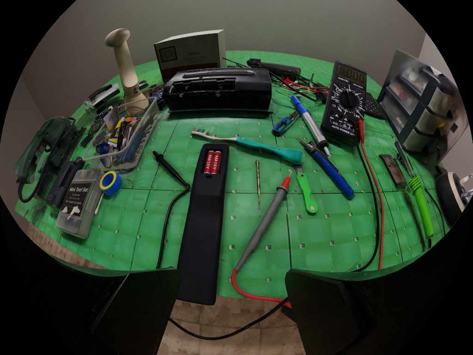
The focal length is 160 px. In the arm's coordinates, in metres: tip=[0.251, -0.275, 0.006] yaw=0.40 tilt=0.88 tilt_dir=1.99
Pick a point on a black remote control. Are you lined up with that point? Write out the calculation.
Black remote control: pixel (195, 255)
Spot straight below the gripper: (235, 273)
Gap right in the image ~ -0.043 m
Gap up in the image ~ 0.018 m
Image right, in the arm's axes = (cos(yaw), sin(yaw)) = (cos(0.40), sin(0.40)) = (0.921, 0.389)
Image up, in the arm's axes = (-sin(yaw), cos(yaw)) = (-0.389, 0.921)
Move = gap right * image right + gap up * image up = -0.043 * (0.921, 0.389) + 0.018 * (-0.389, 0.921) = (-0.047, 0.000) m
Goal = tip + move = (0.251, -0.275) + (-0.047, 0.000) = (0.204, -0.275) m
Distance to move = sqrt((-0.047)**2 + 0.000**2) = 0.047 m
Lined up (within 0.02 m)? 0.047 >= 0.02, so no
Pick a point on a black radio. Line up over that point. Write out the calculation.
Black radio: pixel (209, 91)
Spot straight below the gripper: (235, 273)
Gap right in the image ~ -0.051 m
Gap up in the image ~ 0.301 m
Image right, in the arm's axes = (cos(yaw), sin(yaw)) = (cos(0.40), sin(0.40)) = (0.921, 0.389)
Image up, in the arm's axes = (-sin(yaw), cos(yaw)) = (-0.389, 0.921)
Move = gap right * image right + gap up * image up = -0.051 * (0.921, 0.389) + 0.301 * (-0.389, 0.921) = (-0.164, 0.257) m
Goal = tip + move = (0.251, -0.275) + (-0.164, 0.257) = (0.087, -0.018) m
Distance to move = sqrt((-0.164)**2 + 0.257**2) = 0.305 m
Lined up to begin with (within 0.02 m)? 0.305 >= 0.02, so no
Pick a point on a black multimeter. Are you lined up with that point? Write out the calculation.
Black multimeter: pixel (353, 89)
Spot straight below the gripper: (235, 273)
Gap right in the image ~ 0.246 m
Gap up in the image ~ 0.287 m
Image right, in the arm's axes = (cos(yaw), sin(yaw)) = (cos(0.40), sin(0.40)) = (0.921, 0.389)
Image up, in the arm's axes = (-sin(yaw), cos(yaw)) = (-0.389, 0.921)
Move = gap right * image right + gap up * image up = 0.246 * (0.921, 0.389) + 0.287 * (-0.389, 0.921) = (0.115, 0.360) m
Goal = tip + move = (0.251, -0.275) + (0.115, 0.360) = (0.366, 0.085) m
Distance to move = sqrt(0.115**2 + 0.360**2) = 0.378 m
Lined up (within 0.02 m)? 0.378 >= 0.02, so no
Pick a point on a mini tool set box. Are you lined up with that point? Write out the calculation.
Mini tool set box: pixel (83, 180)
Spot straight below the gripper: (235, 273)
Gap right in the image ~ -0.280 m
Gap up in the image ~ 0.112 m
Image right, in the arm's axes = (cos(yaw), sin(yaw)) = (cos(0.40), sin(0.40)) = (0.921, 0.389)
Image up, in the arm's axes = (-sin(yaw), cos(yaw)) = (-0.389, 0.921)
Move = gap right * image right + gap up * image up = -0.280 * (0.921, 0.389) + 0.112 * (-0.389, 0.921) = (-0.301, -0.006) m
Goal = tip + move = (0.251, -0.275) + (-0.301, -0.006) = (-0.050, -0.281) m
Distance to move = sqrt((-0.301)**2 + (-0.006)**2) = 0.301 m
Lined up (within 0.02 m)? 0.301 >= 0.02, so no
